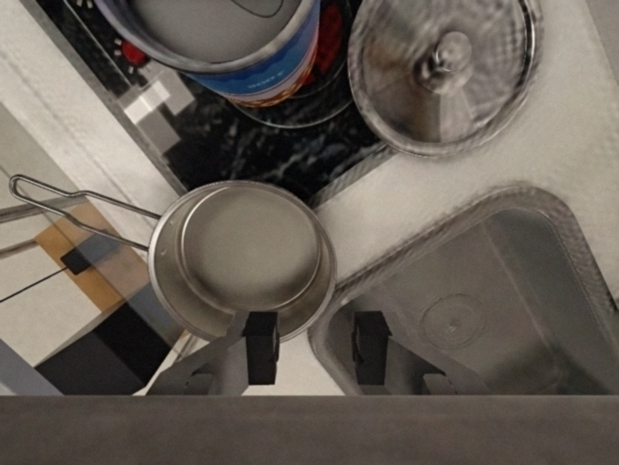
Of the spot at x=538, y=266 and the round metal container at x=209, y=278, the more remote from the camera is the spot at x=538, y=266.
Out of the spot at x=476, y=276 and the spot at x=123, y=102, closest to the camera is the spot at x=123, y=102.
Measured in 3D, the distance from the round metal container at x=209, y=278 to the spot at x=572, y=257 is 223 mm.
